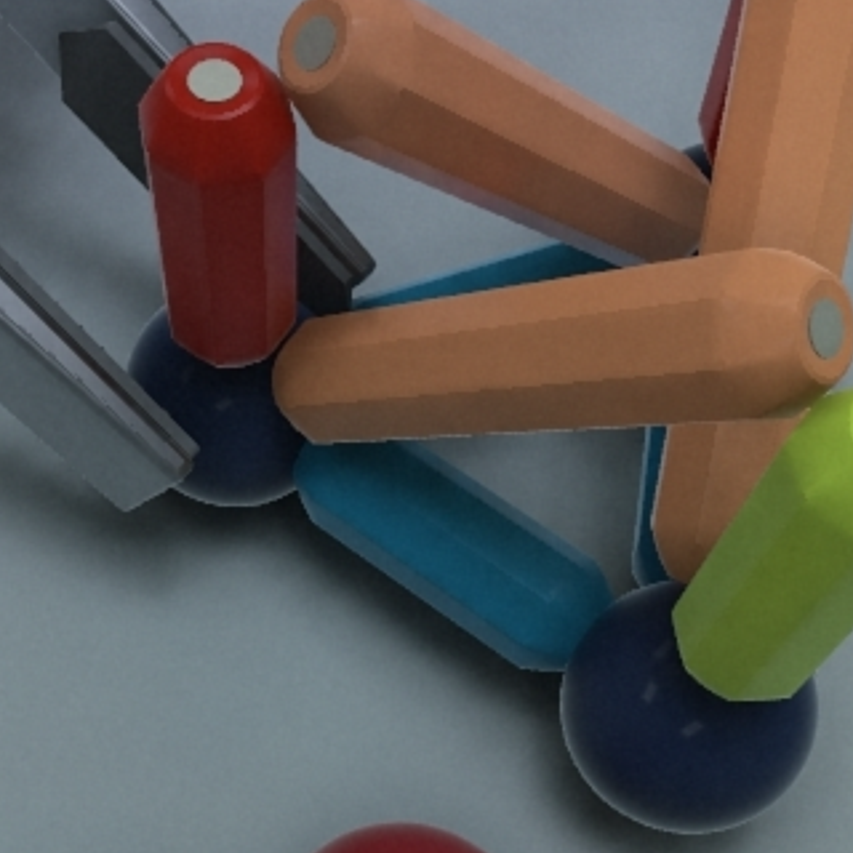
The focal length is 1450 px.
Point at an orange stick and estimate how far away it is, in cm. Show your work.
Position in the image: (539, 339)
Edges: (559, 277), (567, 428)
Apparent size = √((567 − 559)² + (428 − 277)²) = 151 px
Physical size ≈ 1.7 cm
Distance = focal length × physical size / apparent size = 1450 × 1.7 / 151 = 16.3 cm
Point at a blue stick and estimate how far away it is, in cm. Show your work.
Position in the image: (438, 534)
Edges: (413, 591), (484, 485)
Apparent size = √((484 − 413)² + (591 − 485)²) = 128 px
Physical size ≈ 1.8 cm
Distance = focal length × physical size / apparent size = 1450 × 1.8 / 128 = 20.4 cm
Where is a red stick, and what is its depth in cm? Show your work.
Position in the image: (209, 281)
Edges: (152, 214), (295, 194)
Apparent size = √((295 − 152)² + (214 − 194)²) = 144 px
Physical size ≈ 1.7 cm
Distance = focal length × physical size / apparent size = 1450 × 1.7 / 144 = 17.1 cm
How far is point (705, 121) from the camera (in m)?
0.214
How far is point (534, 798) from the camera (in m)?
0.207
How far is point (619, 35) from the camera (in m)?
0.284
